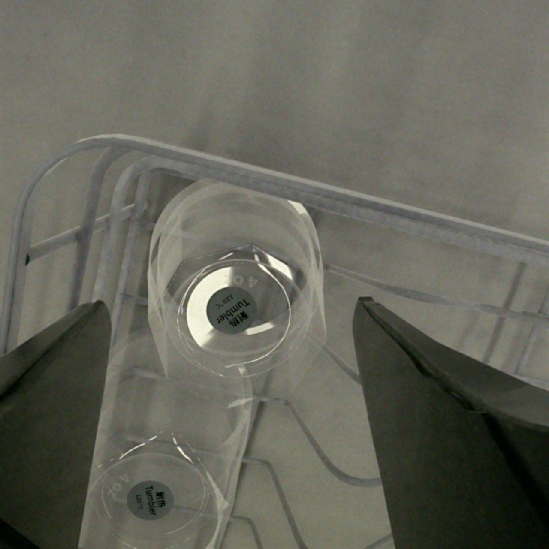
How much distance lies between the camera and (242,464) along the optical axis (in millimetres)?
287

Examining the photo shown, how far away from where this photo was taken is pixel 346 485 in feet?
0.974

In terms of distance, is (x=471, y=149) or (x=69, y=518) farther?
(x=471, y=149)

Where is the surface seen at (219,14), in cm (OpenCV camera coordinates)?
(-2.1, -9.8, 22.6)

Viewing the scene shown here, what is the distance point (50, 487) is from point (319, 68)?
0.186m

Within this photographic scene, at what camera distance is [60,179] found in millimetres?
238

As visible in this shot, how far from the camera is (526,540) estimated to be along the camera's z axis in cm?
6.9

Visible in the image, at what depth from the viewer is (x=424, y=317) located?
274 mm

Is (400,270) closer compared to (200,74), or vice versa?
(200,74)

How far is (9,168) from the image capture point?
0.234 m

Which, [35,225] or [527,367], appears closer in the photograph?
[35,225]

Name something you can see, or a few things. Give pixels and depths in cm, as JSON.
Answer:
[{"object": "clear cup", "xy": [235, 269], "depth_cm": 16.0}, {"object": "white wire dish rack", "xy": [246, 174], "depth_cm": 12.7}]

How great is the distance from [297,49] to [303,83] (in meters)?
0.013

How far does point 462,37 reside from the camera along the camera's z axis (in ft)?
0.784

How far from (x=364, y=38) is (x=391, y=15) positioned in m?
0.013

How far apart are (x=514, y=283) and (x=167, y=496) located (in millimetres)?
181

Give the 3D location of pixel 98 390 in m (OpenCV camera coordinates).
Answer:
(-0.041, 0.027, 0.138)

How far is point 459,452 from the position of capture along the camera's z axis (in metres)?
0.088
